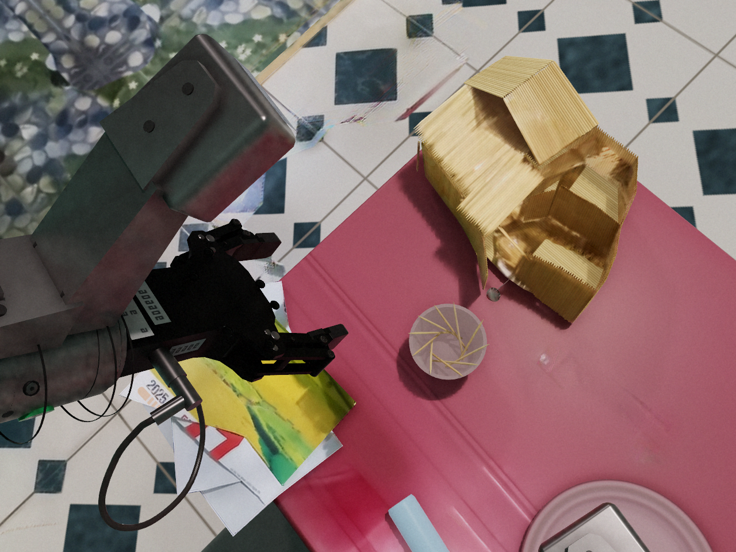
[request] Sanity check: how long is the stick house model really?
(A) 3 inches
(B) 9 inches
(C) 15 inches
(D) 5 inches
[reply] (B)
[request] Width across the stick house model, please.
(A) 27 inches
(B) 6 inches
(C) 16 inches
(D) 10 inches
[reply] (B)
